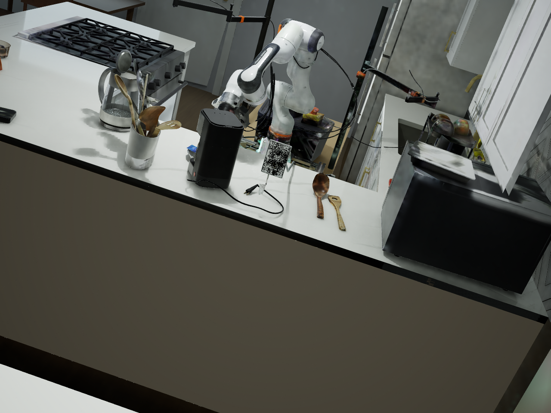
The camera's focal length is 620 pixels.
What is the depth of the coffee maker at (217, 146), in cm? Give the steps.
Real span ~ 14.8 cm
Edges: (198, 142), (237, 152)
Apparent span = sqrt((237 - 198)**2 + (152 - 142)**2) = 40 px
Depth = focal length * real span / apparent span = 620 * 14.8 / 40 = 229.4 cm
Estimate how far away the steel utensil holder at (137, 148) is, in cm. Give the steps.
Real span ~ 10.5 cm
Edges: (127, 143), (156, 148)
Apparent span = sqrt((156 - 127)**2 + (148 - 143)**2) = 29 px
Depth = focal length * real span / apparent span = 620 * 10.5 / 29 = 224.5 cm
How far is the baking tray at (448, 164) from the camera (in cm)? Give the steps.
Real span ~ 23.7 cm
Edges: (410, 148), (474, 173)
Apparent span = sqrt((474 - 410)**2 + (173 - 148)**2) = 69 px
Depth = focal length * real span / apparent span = 620 * 23.7 / 69 = 213.0 cm
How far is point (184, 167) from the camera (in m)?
2.436
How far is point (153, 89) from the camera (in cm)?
340.0
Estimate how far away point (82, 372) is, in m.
2.589
